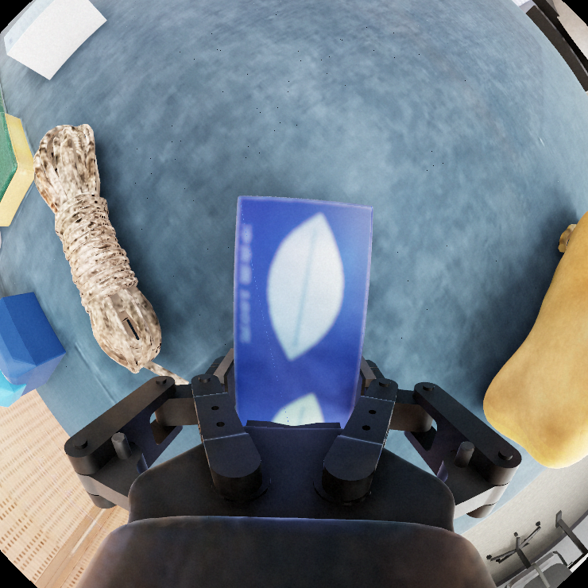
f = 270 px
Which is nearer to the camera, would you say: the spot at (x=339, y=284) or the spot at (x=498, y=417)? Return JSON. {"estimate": "spot at (x=339, y=284)"}
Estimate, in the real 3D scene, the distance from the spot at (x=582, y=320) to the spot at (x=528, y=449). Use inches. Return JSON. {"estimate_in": 3.2}
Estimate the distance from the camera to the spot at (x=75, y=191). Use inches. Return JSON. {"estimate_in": 4.7}
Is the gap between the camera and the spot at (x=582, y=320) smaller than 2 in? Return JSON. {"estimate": false}
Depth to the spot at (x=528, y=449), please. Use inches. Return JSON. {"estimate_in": 3.9}
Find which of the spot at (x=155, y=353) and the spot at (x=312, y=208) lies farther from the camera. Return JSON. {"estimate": "spot at (x=155, y=353)"}
